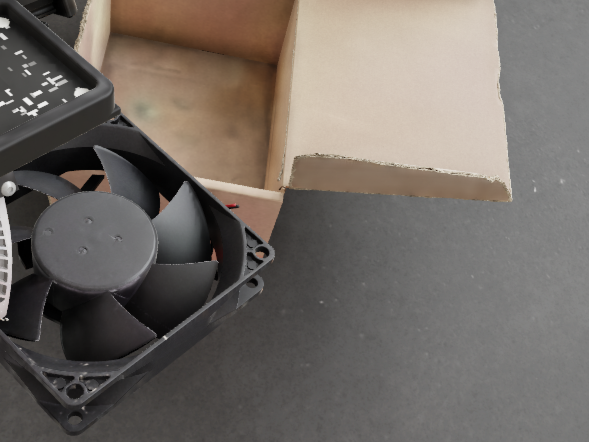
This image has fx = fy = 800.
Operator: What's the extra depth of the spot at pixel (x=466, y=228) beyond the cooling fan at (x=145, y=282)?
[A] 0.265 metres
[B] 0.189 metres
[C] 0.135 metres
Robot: [A]
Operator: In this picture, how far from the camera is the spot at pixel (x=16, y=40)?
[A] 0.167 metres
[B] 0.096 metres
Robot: [A]
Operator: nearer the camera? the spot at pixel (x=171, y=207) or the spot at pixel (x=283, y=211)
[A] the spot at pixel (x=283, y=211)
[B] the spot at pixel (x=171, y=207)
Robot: [B]
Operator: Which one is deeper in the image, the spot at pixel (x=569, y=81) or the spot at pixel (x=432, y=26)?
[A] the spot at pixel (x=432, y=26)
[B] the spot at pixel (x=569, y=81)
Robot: [B]
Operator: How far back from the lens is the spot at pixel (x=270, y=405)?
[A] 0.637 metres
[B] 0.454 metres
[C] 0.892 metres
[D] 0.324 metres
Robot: [B]
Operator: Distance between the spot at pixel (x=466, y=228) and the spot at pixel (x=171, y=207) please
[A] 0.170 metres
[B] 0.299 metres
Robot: [B]
